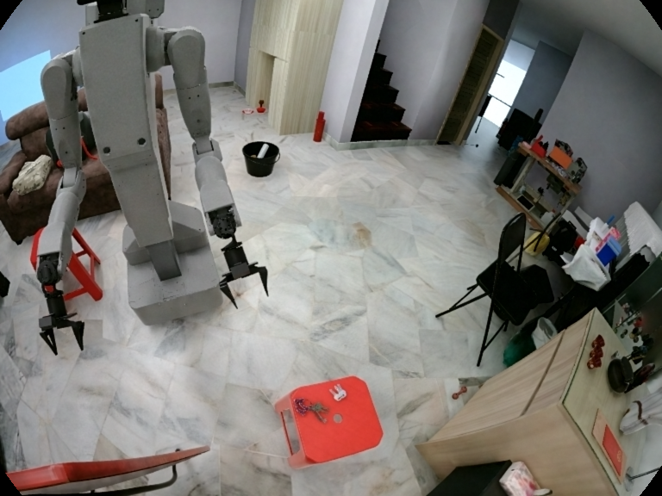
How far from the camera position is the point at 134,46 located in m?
0.435

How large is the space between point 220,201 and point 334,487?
1.291m

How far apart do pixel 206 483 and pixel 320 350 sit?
0.926 metres

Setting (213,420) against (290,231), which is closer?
(213,420)

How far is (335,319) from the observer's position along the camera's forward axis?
1550 mm

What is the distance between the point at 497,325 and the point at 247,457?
185.2 cm

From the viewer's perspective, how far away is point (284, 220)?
2023 mm

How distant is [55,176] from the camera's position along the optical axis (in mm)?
1208

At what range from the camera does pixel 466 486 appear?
0.640m

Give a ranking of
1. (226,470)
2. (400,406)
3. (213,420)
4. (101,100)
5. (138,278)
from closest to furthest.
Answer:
(101,100), (226,470), (213,420), (138,278), (400,406)

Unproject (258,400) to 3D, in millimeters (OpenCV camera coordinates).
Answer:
(-353, 741, 1148)

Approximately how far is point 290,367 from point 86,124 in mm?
2176

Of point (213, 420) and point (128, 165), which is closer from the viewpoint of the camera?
point (128, 165)

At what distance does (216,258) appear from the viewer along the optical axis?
5.459 ft

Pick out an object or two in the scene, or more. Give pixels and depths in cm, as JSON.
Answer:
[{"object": "folding table", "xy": [159, 462], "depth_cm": 31.3}, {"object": "wooden cabinet drawer", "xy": [550, 383], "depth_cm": 62.4}, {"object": "red plastic stool", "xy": [322, 440], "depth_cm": 73.0}, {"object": "black folding chair", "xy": [502, 274], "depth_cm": 145.5}]

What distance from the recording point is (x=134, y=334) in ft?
3.903

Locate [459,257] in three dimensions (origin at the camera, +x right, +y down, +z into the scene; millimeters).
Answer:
(1092, 77, 2156)

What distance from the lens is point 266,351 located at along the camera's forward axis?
1.335 meters
